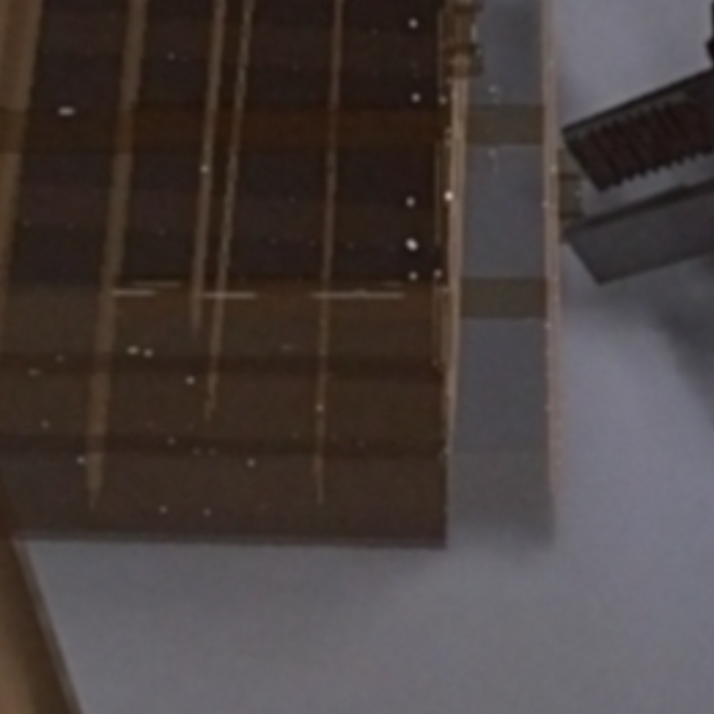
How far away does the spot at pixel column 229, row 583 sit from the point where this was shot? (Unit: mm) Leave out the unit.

967

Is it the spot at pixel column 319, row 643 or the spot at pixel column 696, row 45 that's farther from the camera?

spot at pixel column 696, row 45

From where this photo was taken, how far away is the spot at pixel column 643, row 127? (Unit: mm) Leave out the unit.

1037

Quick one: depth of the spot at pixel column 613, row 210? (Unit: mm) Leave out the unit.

1015

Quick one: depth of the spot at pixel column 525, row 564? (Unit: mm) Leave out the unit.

971

